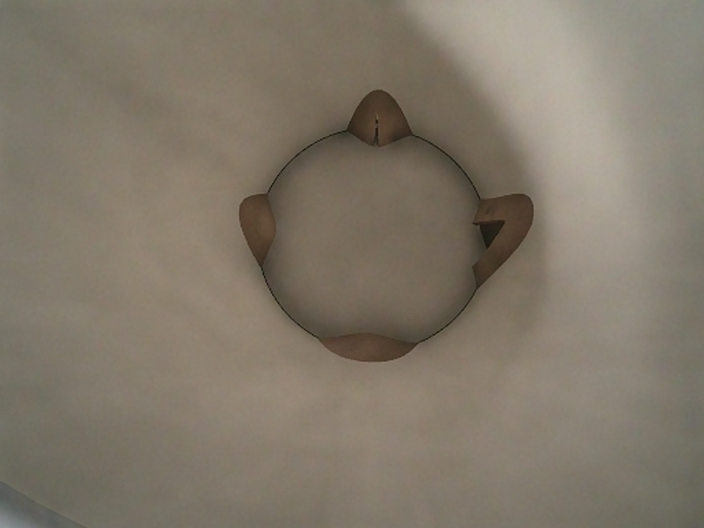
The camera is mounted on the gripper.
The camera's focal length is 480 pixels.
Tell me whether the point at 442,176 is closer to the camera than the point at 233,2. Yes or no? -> No.
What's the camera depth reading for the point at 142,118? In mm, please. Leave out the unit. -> 73
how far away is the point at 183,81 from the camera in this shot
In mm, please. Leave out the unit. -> 81
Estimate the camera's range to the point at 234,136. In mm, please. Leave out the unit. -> 103
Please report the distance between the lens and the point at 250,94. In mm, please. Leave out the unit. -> 100
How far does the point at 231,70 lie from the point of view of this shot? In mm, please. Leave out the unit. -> 91
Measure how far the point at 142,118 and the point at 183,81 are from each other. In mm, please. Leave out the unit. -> 12
